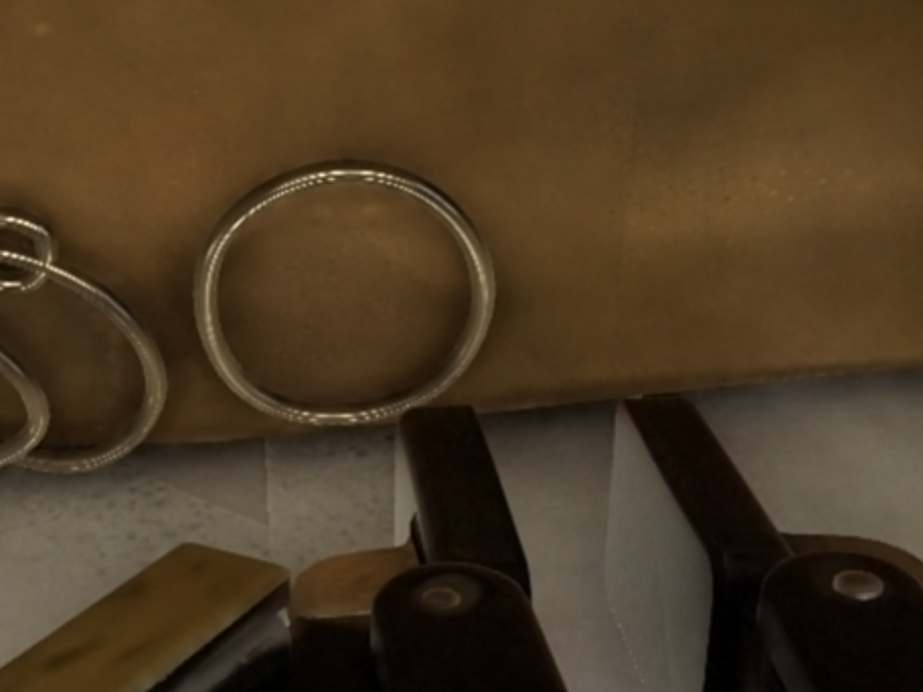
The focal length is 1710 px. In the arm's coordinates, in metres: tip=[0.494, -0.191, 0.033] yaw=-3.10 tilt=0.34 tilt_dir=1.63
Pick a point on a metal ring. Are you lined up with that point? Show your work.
Metal ring: at (383, 175)
Where the gripper would land: (498, 274)
Offset right in the picture ~ -0.014 m
Offset up in the picture ~ 0.016 m
Picture right, in the arm's axes = (cos(yaw), sin(yaw)) = (cos(-3.10), sin(-3.10)) = (-0.999, -0.042)
Picture up, in the arm's axes = (-sin(yaw), cos(yaw)) = (0.042, -0.999)
Move = offset right * picture right + offset up * picture up = -0.014 * (-0.999, -0.042) + 0.016 * (0.042, -0.999) = (0.015, -0.015) m
Goal = tip + move = (0.494, -0.191) + (0.015, -0.015) = (0.509, -0.206) m
Distance to move = sqrt(0.015**2 + (-0.015)**2) = 0.021 m
Lined up (within 0.02 m)? 0.021 >= 0.02, so no
